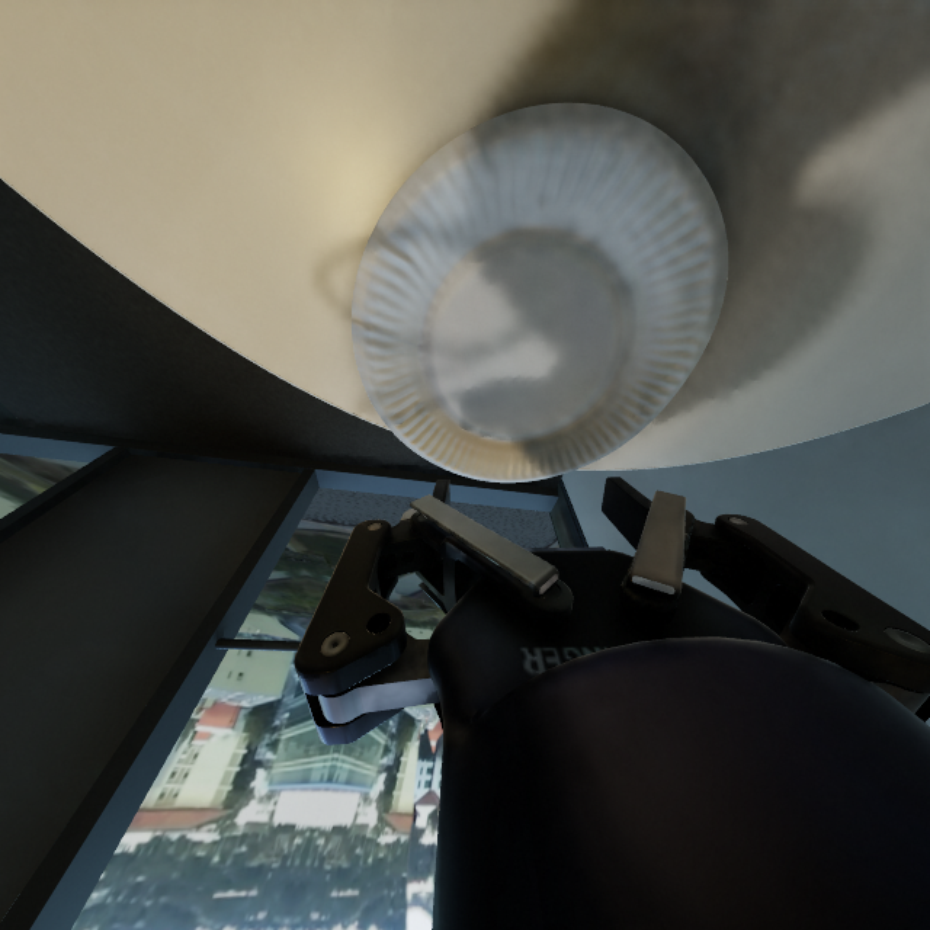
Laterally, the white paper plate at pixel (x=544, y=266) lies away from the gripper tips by 1.3 cm right.
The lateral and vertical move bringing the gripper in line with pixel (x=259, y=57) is 12.5 cm left and 19.5 cm up.
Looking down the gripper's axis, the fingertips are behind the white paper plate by 4.7 cm.
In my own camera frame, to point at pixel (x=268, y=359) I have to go up.
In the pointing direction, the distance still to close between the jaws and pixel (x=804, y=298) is 5.8 cm.
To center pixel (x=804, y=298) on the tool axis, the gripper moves 18.7 cm right and 10.8 cm up.
